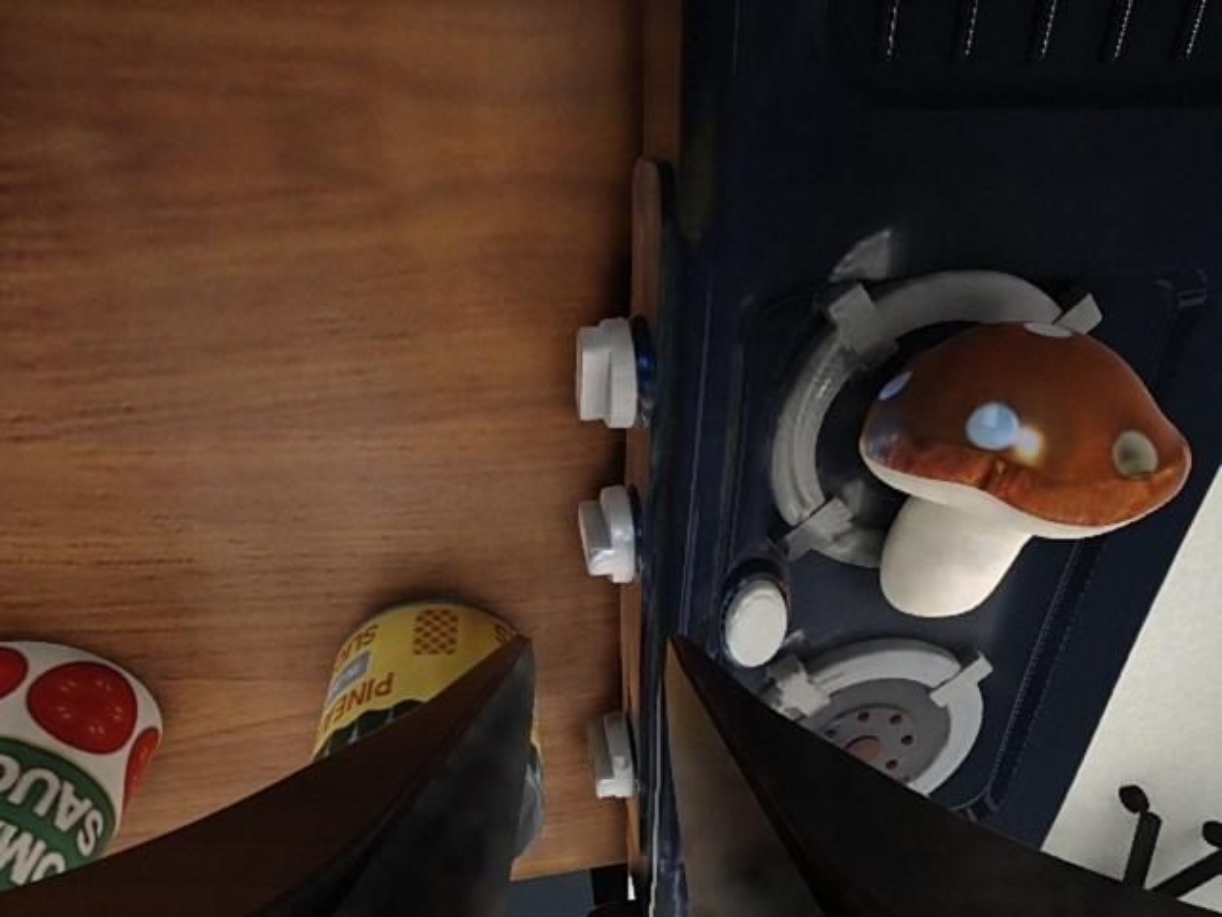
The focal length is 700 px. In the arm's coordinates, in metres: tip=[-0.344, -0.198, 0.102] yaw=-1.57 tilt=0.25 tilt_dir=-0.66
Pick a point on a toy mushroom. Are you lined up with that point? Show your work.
Toy mushroom: at (1066, 440)
Spot straight below the gripper: (551, 404)
Gap right in the picture ≈ 0.081 m
Gap up in the picture ≈ 0.028 m (measured parallel to the ground, though from here the point appears below the landing spot)
Picture right, in the arm's axes = (cos(yaw), sin(yaw)) = (cos(-1.57), sin(-1.57)) = (0.001, -1.000)
Picture up, in the arm's axes = (-sin(yaw), cos(yaw)) = (1.000, 0.001)
Move = gap right · picture right + gap up · picture up = 0.081 · (0.001, -1.000) + 0.028 · (1.000, 0.001) = (0.028, -0.081) m
Target = tip + move = (-0.344, -0.198) + (0.028, -0.081) = (-0.316, -0.279) m
Length of the move = √(0.028² + (-0.081)²) = 0.086 m
Lined up (within 0.02 m)? 0.086 ≥ 0.02, so no
